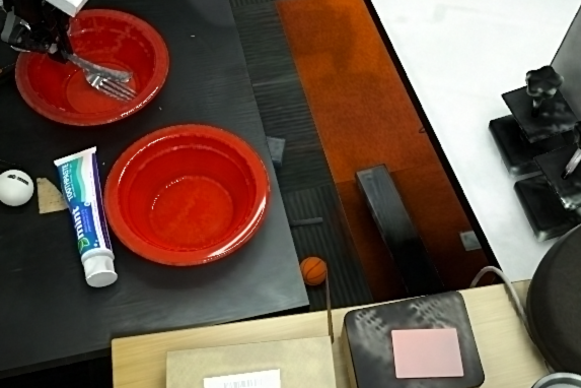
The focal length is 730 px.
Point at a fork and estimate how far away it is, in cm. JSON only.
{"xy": [101, 71], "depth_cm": 82.1}
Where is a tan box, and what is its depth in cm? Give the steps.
Position in the image: (264, 383)
Endpoints: (166, 364), (331, 347)
Size in the image = sqrt((331 - 166)^2 + (364 - 347)^2) = 166 px
Physical size: about 15.5 cm
Depth = focal length * physical size / size in the image = 730 * 15.5 / 166 = 68.2 cm
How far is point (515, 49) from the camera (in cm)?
109.6
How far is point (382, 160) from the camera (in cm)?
176.3
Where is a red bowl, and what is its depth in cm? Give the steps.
Position in the image: (193, 205)
Endpoints: (104, 195), (269, 195)
Size in the image = 269 - 104 = 165 px
Physical size: about 17.6 cm
Depth = focal length * physical size / size in the image = 730 * 17.6 / 165 = 77.9 cm
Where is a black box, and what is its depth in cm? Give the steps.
Position in the image: (439, 358)
Endpoints: (347, 368), (474, 340)
Size in the image = sqrt((474 - 347)^2 + (368 - 340)^2) = 130 px
Physical size: about 12.5 cm
Depth = focal length * physical size / size in the image = 730 * 12.5 / 130 = 70.2 cm
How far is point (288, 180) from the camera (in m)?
1.722
